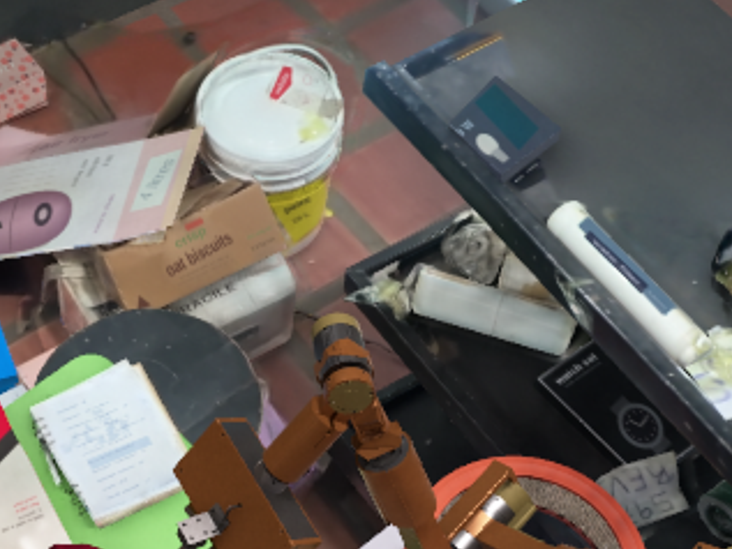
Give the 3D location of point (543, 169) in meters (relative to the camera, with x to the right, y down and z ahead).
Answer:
(0.212, -0.126, 1.925)

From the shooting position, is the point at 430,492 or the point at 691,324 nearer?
the point at 430,492

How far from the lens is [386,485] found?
154.7cm

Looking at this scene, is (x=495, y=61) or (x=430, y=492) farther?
(x=495, y=61)

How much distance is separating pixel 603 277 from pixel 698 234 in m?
0.156

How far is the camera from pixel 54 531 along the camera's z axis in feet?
6.364

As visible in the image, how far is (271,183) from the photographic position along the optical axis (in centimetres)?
295.4

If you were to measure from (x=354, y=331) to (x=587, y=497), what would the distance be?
554 mm

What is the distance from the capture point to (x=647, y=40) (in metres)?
2.068

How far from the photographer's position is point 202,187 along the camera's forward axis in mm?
2889

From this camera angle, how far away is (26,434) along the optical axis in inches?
81.16

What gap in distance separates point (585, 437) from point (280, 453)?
85.3cm

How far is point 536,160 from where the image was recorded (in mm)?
1932

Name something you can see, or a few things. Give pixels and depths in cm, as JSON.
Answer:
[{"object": "spiral notebook", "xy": [88, 434], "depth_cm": 204.7}]

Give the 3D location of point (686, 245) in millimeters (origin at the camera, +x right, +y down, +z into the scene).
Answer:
(371, -32, 1876)

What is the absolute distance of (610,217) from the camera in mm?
1890

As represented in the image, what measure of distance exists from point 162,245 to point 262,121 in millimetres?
336
